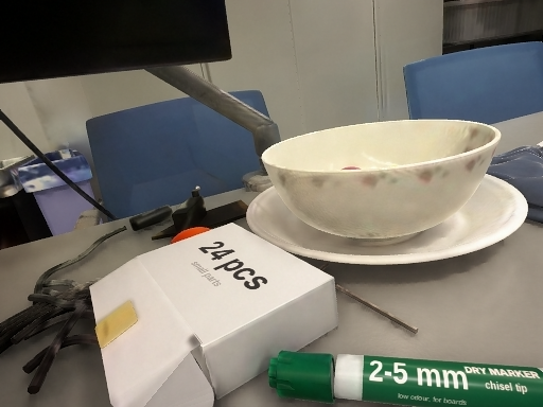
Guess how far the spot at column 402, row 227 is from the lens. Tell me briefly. Close to 205 mm.
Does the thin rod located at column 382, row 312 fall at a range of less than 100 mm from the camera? no
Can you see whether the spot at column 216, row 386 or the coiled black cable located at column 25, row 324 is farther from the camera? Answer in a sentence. The more distant is the coiled black cable located at column 25, row 324.
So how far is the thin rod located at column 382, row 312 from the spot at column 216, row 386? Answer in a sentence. The distance is about 97 mm.
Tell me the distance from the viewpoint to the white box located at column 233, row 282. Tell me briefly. Around 174 mm.
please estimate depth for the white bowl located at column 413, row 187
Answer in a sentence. It's about 182 mm away.
